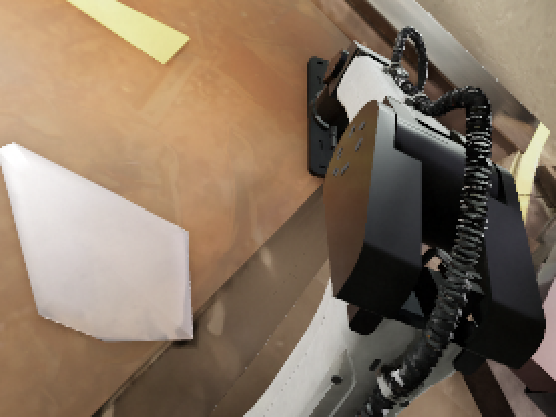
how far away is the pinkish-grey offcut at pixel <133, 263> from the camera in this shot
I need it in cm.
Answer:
41.5 centimetres.
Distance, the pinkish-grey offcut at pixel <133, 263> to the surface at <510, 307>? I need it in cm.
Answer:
34.6 centimetres.
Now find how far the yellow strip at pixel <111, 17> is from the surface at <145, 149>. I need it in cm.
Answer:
19.1 centimetres.
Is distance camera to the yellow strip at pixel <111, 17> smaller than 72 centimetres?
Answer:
Yes.
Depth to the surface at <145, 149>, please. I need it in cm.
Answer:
46.3 centimetres.
